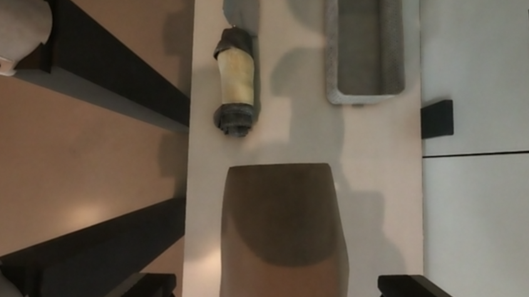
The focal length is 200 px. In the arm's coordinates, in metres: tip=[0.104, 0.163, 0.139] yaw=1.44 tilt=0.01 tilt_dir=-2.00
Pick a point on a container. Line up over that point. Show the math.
Container: at (374, 26)
Where the gripper would land: (272, 218)
Error right in the picture ≈ 0.182 m
Error up in the picture ≈ 0.290 m
Picture right, in the arm's axes = (cos(yaw), sin(yaw)) = (cos(1.44), sin(1.44)) = (0.130, 0.991)
Picture up, in the arm's axes = (-sin(yaw), cos(yaw)) = (-0.991, 0.130)
Move = error right · picture right + error up · picture up = 0.182 · (0.130, 0.991) + 0.290 · (-0.991, 0.130) = (-0.264, 0.218) m
New position = tip + move = (0.104, 0.163) + (-0.264, 0.218) = (-0.160, 0.381) m
Distance to move = √((-0.264)² + 0.218²) = 0.342 m
Lined up before the move (within 0.02 m)? 0.342 ≥ 0.02, so no
